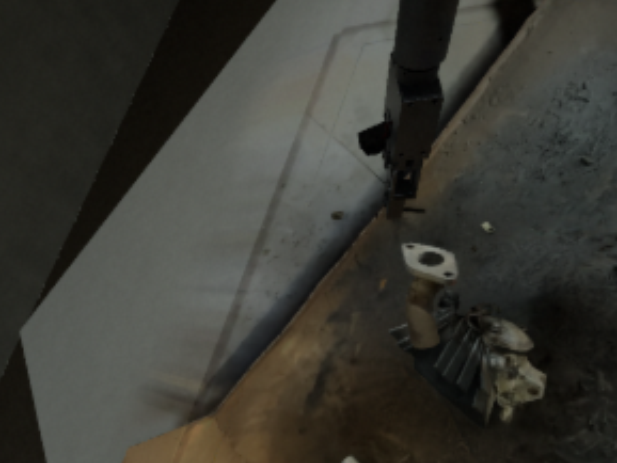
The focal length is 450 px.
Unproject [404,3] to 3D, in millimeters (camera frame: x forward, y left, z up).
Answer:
(438, -78, 191)

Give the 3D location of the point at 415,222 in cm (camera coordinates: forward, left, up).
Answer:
(70.7, -15.4, 0.4)

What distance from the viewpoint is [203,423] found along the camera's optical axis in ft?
2.25

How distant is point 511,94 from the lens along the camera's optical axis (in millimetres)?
745

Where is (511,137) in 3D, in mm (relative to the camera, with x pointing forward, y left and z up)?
(704, -279, 122)

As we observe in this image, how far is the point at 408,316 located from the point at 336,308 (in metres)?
0.24

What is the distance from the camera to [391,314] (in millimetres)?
643

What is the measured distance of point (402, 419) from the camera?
0.56 metres

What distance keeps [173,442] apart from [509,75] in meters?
0.80

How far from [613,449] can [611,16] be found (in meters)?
0.58

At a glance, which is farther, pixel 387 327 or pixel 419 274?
pixel 387 327

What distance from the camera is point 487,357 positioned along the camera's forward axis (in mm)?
482

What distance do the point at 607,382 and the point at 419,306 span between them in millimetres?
209

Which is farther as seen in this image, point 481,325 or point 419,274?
point 481,325

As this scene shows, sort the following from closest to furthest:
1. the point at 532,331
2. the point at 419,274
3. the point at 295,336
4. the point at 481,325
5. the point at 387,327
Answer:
the point at 419,274, the point at 481,325, the point at 532,331, the point at 387,327, the point at 295,336

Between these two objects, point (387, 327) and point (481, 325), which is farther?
point (387, 327)

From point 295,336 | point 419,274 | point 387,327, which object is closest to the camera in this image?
point 419,274

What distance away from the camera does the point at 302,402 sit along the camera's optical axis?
63.6cm

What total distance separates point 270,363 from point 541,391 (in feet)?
1.24

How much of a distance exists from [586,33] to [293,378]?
2.113ft

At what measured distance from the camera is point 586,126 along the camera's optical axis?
65.5cm

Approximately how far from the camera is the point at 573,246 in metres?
0.58

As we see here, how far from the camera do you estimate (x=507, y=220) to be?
636 millimetres
